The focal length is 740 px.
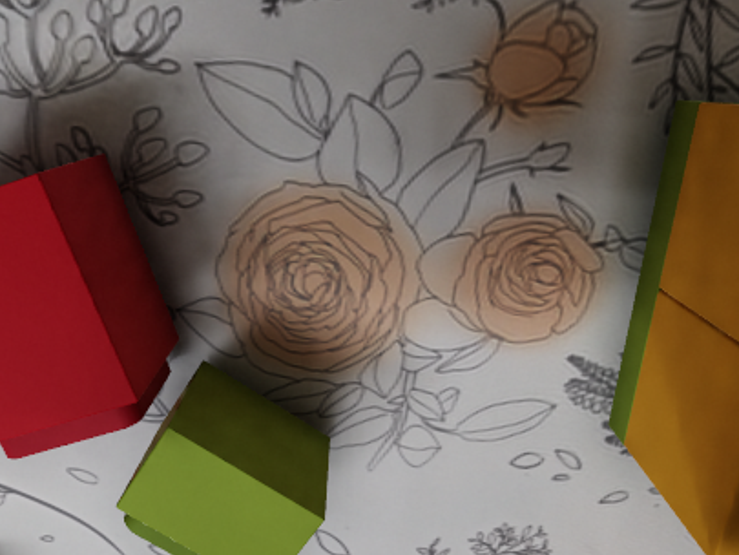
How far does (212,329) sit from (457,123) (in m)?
0.062

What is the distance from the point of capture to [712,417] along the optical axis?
11.3 cm

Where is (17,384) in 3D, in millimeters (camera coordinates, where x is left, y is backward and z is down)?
(58, -116, 17)

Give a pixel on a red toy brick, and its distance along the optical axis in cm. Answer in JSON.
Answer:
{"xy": [42, 329], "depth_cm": 11.4}

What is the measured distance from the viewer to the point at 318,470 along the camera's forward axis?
0.138m

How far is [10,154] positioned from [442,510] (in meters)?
0.114

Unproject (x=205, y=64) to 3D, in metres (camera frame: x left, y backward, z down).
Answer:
(0.030, -0.136, -0.038)

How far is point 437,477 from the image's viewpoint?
157 millimetres

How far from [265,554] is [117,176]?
2.97 inches

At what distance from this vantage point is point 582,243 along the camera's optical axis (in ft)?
0.477

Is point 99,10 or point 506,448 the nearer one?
point 99,10

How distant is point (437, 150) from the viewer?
0.460 feet

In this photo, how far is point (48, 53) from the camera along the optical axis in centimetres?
13.4

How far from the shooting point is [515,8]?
0.135 m

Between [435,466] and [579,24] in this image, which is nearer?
[579,24]

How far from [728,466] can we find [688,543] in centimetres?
6.7

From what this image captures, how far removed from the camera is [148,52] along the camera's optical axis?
0.135m
